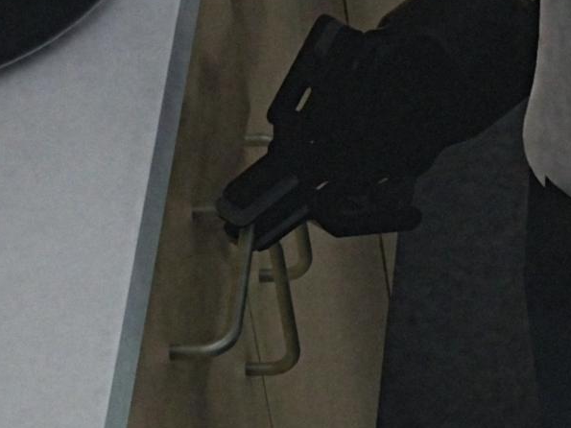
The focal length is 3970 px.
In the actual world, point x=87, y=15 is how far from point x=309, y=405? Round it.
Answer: 0.6 m.
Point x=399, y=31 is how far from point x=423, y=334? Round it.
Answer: 1.0 m.
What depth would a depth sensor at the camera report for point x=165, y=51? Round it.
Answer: 1.8 m.
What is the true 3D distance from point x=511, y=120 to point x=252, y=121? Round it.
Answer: 0.9 m.
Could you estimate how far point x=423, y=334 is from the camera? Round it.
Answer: 2.9 m.
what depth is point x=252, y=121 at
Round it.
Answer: 2.2 m.
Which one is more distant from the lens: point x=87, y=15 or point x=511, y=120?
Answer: Point x=511, y=120.
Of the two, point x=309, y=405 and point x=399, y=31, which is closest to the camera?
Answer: Point x=399, y=31.
